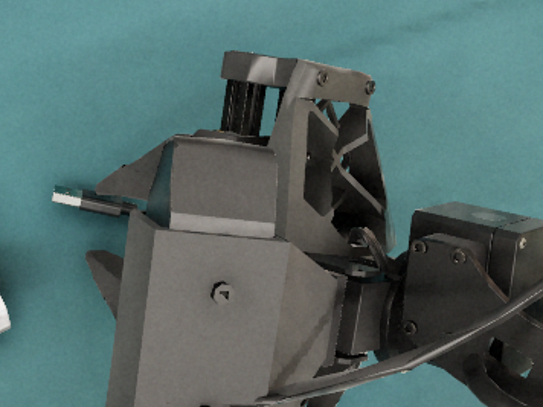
The direct distance between the black usb plug at (x=92, y=205) and the point at (x=359, y=43) works out to 17 centimeters.
From where the picture was taken, the black usb plug at (x=92, y=205) is about 40 centimeters away.
The point at (x=159, y=69) and the point at (x=145, y=57) sit about 1 centimeter from each other.
The vector from the point at (x=57, y=285) to the point at (x=476, y=326) has a length of 22 centimeters.
Relative to the camera, the point at (x=359, y=43) sits at a depth of 48 centimeters.
Relative to the camera, the point at (x=57, y=285) sits at a depth of 40 centimeters.
The point at (x=159, y=69) appears at a camera distance of 45 centimeters.
